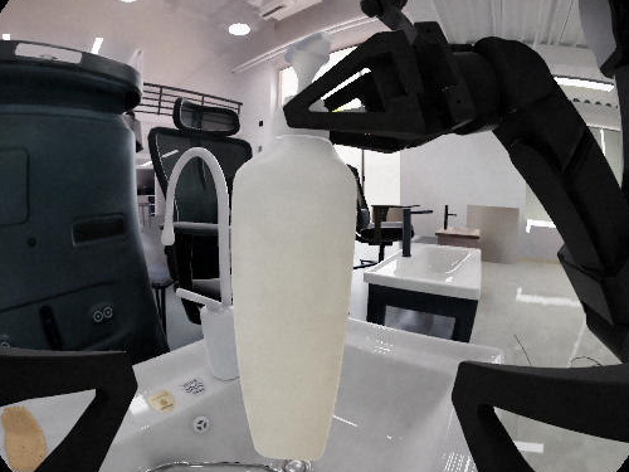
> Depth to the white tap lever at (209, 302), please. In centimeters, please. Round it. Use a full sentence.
The depth of the white tap lever at (209, 302) is 34 centimeters.
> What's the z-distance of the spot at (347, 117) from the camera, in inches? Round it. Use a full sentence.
Relative to the camera, the spot at (347, 117) sits at a depth of 5 inches.
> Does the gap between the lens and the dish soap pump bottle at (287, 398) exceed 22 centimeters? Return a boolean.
false
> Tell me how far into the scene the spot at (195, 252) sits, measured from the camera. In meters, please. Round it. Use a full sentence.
From where the picture was taken, the spot at (195, 252) is about 0.87 meters away.
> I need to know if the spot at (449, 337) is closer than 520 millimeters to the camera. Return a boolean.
false
